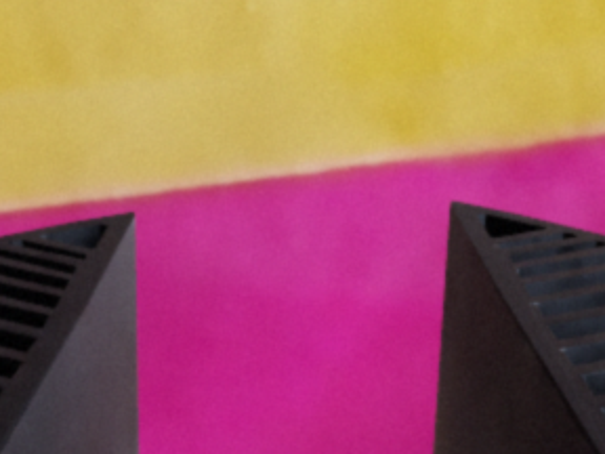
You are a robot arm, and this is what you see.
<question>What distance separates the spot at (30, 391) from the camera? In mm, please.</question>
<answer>65 mm</answer>
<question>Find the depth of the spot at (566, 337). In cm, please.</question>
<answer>7.2 cm</answer>
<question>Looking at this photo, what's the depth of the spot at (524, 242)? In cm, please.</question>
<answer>8.6 cm</answer>
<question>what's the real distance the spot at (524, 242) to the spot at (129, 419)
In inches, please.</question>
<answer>1.3 in</answer>
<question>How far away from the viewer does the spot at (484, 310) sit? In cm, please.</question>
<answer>8.1 cm</answer>
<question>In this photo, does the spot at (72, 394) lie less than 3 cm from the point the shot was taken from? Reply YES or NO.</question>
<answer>NO</answer>
